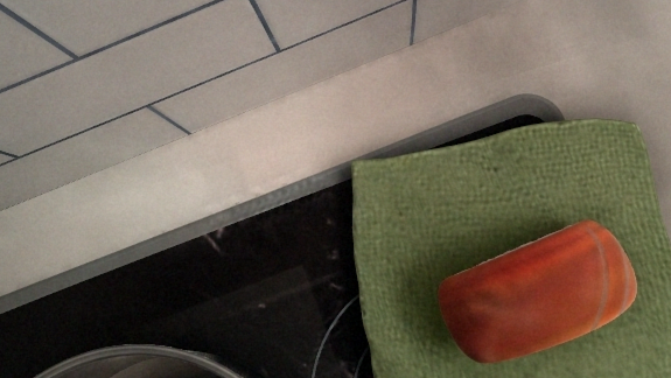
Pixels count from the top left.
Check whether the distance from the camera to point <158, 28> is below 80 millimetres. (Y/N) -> N
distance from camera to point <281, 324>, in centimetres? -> roughly 17.8 centimetres
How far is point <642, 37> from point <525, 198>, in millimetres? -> roughly 85 millimetres
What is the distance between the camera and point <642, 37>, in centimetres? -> roughly 18.5 centimetres
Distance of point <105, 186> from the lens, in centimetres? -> roughly 20.0 centimetres
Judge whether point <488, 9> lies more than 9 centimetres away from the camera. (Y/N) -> Y
